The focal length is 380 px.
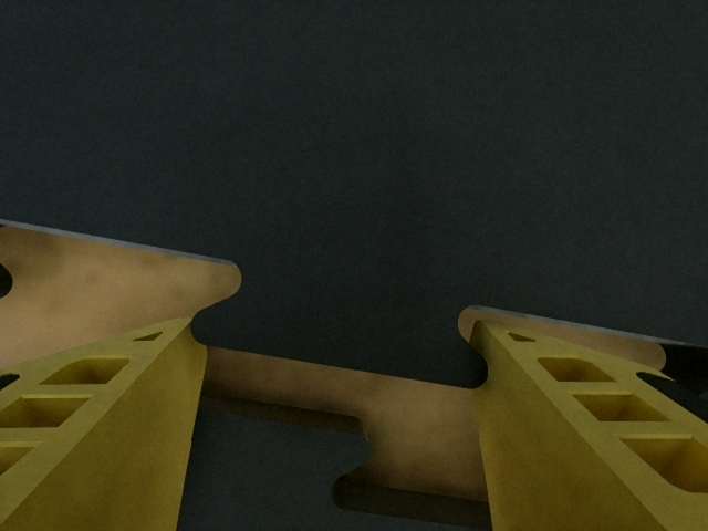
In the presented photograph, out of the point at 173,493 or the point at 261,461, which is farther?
the point at 261,461

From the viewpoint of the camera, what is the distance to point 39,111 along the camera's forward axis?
8.5 cm

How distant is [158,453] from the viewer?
7.2cm

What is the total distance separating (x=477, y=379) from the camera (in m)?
0.087

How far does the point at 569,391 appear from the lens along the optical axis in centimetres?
6.3

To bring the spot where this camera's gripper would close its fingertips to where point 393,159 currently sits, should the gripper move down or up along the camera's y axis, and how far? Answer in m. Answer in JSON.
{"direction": "up", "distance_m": 0.042}

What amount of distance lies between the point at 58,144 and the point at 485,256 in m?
0.101

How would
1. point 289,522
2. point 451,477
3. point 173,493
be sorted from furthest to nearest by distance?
point 451,477 > point 289,522 > point 173,493

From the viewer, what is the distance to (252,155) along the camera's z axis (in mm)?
88

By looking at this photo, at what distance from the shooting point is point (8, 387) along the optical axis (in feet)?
0.198

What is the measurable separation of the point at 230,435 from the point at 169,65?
3.64 inches

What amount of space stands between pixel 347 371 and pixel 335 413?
0.53 inches

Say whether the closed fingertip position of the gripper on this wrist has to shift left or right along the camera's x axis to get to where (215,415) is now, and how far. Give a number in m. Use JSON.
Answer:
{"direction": "left", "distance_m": 0.033}

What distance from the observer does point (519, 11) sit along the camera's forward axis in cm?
9.9

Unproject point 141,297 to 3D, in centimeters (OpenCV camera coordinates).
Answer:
(-6.6, 1.0, 11.8)

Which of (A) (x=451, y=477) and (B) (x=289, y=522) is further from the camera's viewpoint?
(A) (x=451, y=477)

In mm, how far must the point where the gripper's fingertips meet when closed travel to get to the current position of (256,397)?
41

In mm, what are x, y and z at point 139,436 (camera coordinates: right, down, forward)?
(-36, 29, 65)

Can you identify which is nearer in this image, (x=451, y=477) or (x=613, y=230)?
(x=613, y=230)

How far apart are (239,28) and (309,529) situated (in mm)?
127

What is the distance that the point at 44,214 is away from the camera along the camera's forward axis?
0.272 feet

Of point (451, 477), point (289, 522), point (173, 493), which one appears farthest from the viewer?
point (451, 477)

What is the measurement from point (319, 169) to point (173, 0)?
54 mm

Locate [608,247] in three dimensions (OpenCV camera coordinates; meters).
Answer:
(0.063, -0.004, 0.093)

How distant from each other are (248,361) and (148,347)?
0.152 feet

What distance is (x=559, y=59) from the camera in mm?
98

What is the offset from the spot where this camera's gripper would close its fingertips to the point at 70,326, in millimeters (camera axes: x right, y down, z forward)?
(-82, 2, 18)
